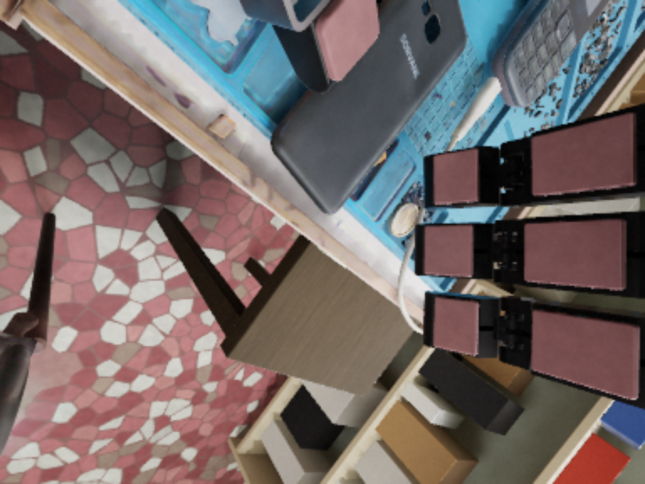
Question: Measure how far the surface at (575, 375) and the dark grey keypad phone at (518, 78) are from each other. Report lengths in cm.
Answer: 16.5

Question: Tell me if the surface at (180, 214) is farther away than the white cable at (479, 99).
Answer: yep

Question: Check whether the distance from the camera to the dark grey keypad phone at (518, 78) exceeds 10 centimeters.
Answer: yep

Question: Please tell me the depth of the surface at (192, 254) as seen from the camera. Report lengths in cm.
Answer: 65.4

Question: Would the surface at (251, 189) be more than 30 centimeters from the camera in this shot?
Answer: nope

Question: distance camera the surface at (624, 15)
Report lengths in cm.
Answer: 28.5

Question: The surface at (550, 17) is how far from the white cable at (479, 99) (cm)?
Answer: 5.6

